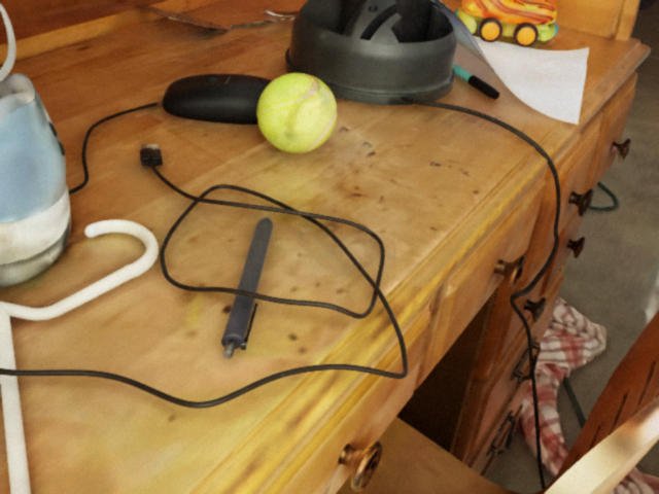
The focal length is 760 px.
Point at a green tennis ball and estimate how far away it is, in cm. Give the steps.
Location: (305, 128)
Endpoints: (256, 113), (336, 113)
Apparent span = 336 - 256 = 80 px
Real span ≈ 6.2 cm
Distance from the camera = focal length · real span / apparent span = 760 · 6.2 / 80 = 58.9 cm
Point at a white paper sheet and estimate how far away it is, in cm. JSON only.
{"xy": [560, 93], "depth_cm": 78.4}
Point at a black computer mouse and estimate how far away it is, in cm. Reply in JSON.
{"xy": [242, 107], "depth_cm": 63.2}
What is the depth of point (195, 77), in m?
0.659
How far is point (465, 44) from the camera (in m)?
0.791
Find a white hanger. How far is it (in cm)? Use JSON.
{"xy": [116, 280], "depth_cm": 43.3}
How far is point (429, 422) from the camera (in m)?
0.957
